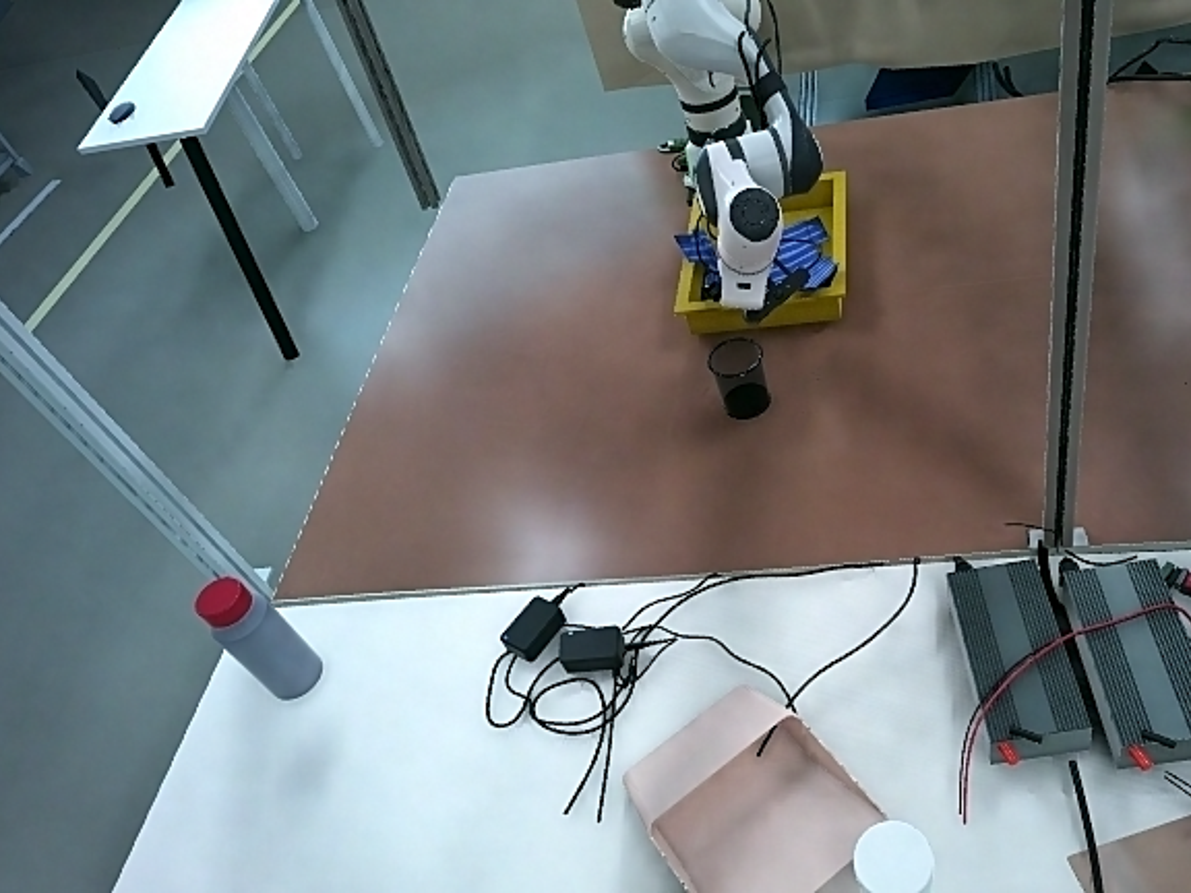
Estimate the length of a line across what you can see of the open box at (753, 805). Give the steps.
Real span: about 22.3 cm
Opposite edges: (672, 868), (828, 748)
Span in pixels = sqrt((828 - 672)^2 + (868 - 748)^2) = 197 px
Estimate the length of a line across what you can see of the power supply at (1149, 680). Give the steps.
Real span: about 16.7 cm
Opposite edges: (1130, 620), (1175, 762)
Span in pixels = sqrt((1175 - 1130)^2 + (762 - 620)^2) = 149 px
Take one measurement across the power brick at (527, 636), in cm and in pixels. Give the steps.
Real span: about 8.9 cm
Opposite edges: (513, 654), (553, 603)
Span in pixels = sqrt((553 - 513)^2 + (654 - 603)^2) = 65 px
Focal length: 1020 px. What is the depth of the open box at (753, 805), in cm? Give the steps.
Distance from the camera = focal length * real span / span in pixels = 1020 * 22.3 / 197 = 115.5 cm
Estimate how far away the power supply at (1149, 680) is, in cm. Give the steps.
Distance from the camera = focal length * real span / span in pixels = 1020 * 16.7 / 149 = 114.3 cm
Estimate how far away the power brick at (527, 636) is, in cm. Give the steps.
Distance from the camera = focal length * real span / span in pixels = 1020 * 8.9 / 65 = 139.7 cm
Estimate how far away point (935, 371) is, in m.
1.660
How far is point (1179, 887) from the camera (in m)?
1.074
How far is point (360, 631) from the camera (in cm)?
153.0
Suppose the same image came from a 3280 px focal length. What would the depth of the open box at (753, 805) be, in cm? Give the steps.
Distance from the camera = focal length * real span / span in pixels = 3280 * 22.3 / 197 = 371.3 cm
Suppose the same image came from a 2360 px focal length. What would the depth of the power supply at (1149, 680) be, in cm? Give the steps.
Distance from the camera = focal length * real span / span in pixels = 2360 * 16.7 / 149 = 264.5 cm
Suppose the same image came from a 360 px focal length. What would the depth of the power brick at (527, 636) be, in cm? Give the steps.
Distance from the camera = focal length * real span / span in pixels = 360 * 8.9 / 65 = 49.3 cm
